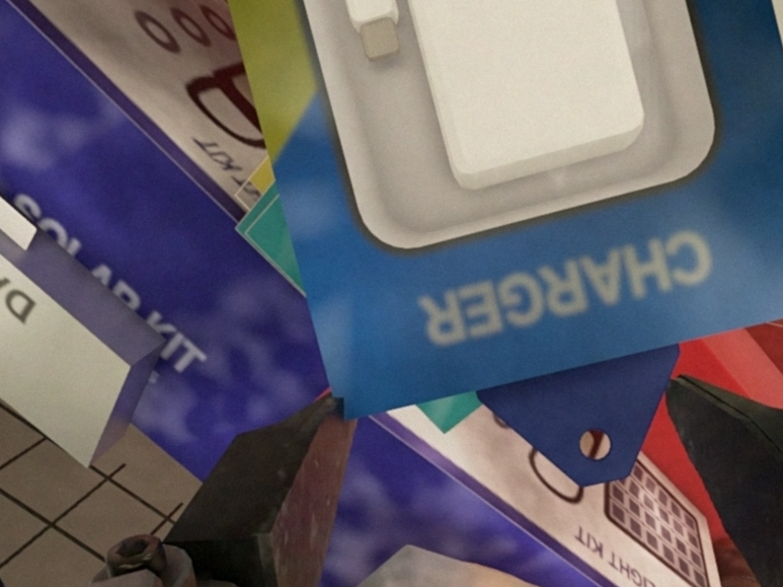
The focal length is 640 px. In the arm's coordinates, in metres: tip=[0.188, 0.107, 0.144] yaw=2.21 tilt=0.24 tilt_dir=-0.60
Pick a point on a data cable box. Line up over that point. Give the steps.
Data cable box: at (45, 369)
Where the gripper would land: (555, 263)
Offset right in the image ≈ -0.222 m
Offset up in the image ≈ -0.058 m
Image right, in the arm's axes = (cos(yaw), sin(yaw)) = (cos(2.21), sin(2.21)) = (-0.597, 0.803)
Image up, in the arm's axes = (-sin(yaw), cos(yaw)) = (-0.803, -0.597)
Move = offset right * image right + offset up * image up = -0.222 * (-0.597, 0.803) + (-0.058) * (-0.803, -0.597) = (0.179, -0.144) m
New position = tip + move = (0.188, 0.107) + (0.179, -0.144) = (0.367, -0.037) m
Length of the move = sqrt(0.179^2 + (-0.144)^2) = 0.230 m
Lined up already (within 0.02 m)? 0.230 >= 0.02, so no
